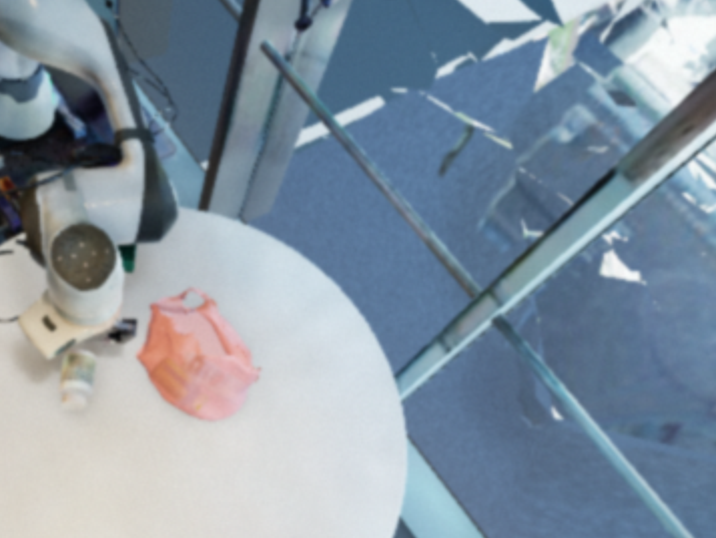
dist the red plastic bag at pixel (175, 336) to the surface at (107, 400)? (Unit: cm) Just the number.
17.3

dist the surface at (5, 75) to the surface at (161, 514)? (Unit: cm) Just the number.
85.1

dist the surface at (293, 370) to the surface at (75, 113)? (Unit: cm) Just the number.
74.5

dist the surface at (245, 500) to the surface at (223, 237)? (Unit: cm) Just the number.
54.6

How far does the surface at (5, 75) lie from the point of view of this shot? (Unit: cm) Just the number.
115.5

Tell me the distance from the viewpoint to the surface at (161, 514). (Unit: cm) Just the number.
97.3

